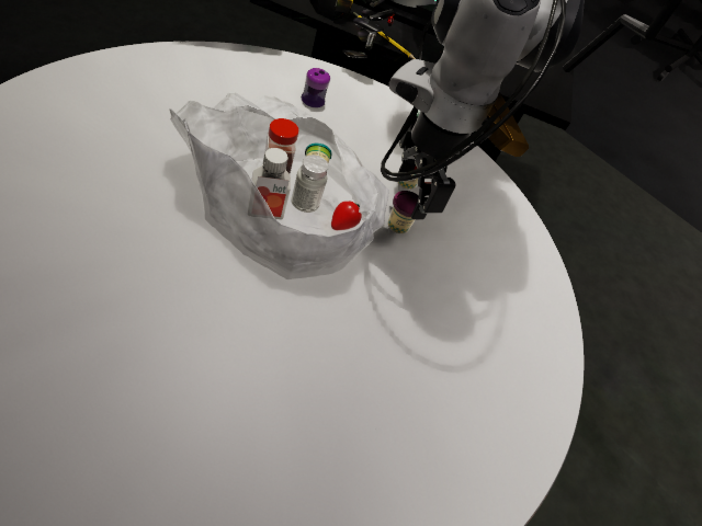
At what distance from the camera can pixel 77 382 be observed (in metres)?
0.64

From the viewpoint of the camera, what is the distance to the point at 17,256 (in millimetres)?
721

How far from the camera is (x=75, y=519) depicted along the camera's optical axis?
56.2 centimetres

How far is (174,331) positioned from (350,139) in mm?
494

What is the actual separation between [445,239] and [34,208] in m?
0.61

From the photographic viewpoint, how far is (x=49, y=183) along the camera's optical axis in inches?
31.63

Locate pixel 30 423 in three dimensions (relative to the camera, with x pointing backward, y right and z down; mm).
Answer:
(-606, -342, 171)

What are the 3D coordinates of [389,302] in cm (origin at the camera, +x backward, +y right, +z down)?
(-82.5, 5.6, 5.8)

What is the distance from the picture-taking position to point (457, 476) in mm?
689

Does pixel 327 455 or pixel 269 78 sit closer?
pixel 327 455

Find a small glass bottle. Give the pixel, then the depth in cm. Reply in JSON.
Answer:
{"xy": [309, 199], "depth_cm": 86.5}

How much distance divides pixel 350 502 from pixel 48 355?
0.38m

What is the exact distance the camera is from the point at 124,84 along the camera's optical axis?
3.176 ft

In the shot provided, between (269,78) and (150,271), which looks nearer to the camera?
(150,271)

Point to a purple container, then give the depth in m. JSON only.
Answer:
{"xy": [319, 96], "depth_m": 1.044}

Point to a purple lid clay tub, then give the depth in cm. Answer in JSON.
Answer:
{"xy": [395, 218], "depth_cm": 89.3}

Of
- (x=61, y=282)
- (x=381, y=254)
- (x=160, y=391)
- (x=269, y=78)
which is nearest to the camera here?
(x=160, y=391)

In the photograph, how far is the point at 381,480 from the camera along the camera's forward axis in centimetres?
66.3

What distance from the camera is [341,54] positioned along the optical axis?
1.30 m

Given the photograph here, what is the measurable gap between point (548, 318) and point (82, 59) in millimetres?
890
